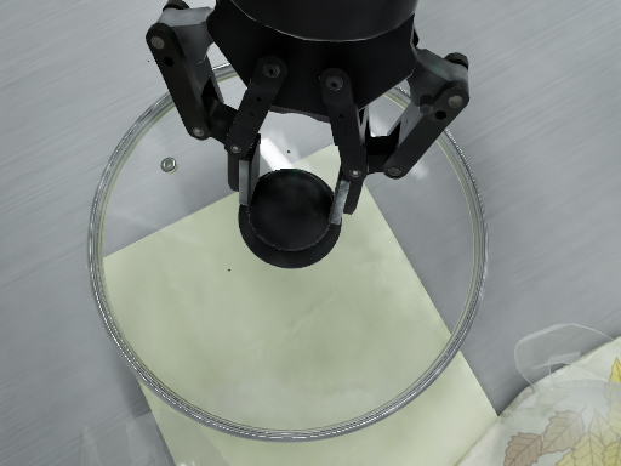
Q: Need the closer of pixel column 254, row 168 and the patterned cloth near column 484, row 442 to the camera.
A: Pixel column 254, row 168, it seems.
Q: Which is the more faraway one, pixel column 68, row 460 or pixel column 203, row 79?
A: Pixel column 68, row 460 is the more distant one.
Q: How far apart are pixel column 3, row 124 and the patterned cloth near column 484, row 442 in real space, point to point?
A: Just about 42.6 cm.
Q: How much distance lies between pixel column 586, row 162 and pixel column 254, row 168, point to point?
A: approx 28.5 cm
